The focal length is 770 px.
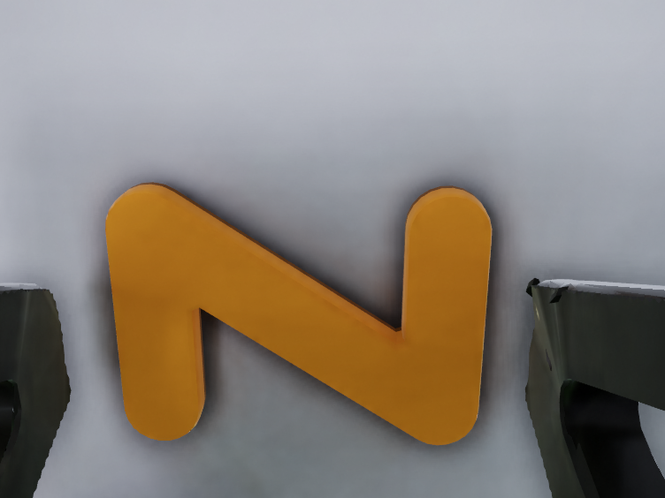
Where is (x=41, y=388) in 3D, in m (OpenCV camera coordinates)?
(-0.029, 0.014, 0.077)

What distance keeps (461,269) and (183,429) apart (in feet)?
0.127

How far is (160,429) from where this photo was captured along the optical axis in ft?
0.307

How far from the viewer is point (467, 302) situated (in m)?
0.087

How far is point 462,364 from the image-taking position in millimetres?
90

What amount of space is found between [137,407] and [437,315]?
0.038m

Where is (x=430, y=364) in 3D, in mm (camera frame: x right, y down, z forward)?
(11, 14, 90)

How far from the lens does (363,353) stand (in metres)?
0.090

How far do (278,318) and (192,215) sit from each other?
1.5 centimetres

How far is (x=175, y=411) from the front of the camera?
0.093 m

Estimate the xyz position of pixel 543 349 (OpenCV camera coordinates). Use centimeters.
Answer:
(2.2, 1.0, 7.9)

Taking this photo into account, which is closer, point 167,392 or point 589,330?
point 589,330

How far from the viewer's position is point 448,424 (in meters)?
0.093

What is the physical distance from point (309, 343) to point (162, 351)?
1.7 cm

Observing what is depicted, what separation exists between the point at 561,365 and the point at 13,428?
0.051m

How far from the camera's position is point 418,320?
8.8 cm

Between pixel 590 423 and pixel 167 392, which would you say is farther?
pixel 167 392

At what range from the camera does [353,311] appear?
0.293 ft

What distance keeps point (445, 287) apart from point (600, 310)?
0.027 m

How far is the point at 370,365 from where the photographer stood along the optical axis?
90 mm
